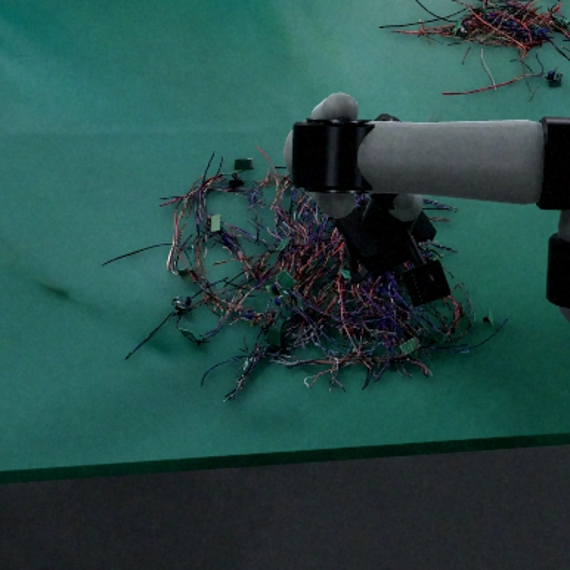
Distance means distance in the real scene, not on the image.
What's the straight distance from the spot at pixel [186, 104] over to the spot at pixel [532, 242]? Roughly 0.49 metres.
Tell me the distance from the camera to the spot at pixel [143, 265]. That's 2.97 metres.
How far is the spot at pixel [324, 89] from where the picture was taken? The camera is 3.28 metres from the spot at pixel [324, 89].
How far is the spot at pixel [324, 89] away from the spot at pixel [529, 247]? Roughly 0.38 metres.
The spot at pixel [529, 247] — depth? The spot at pixel [529, 247] sits about 3.07 metres away.
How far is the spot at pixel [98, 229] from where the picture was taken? Approximately 3.01 metres.
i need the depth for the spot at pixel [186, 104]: 3.22 metres.
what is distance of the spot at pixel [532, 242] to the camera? Close to 3.08 metres.
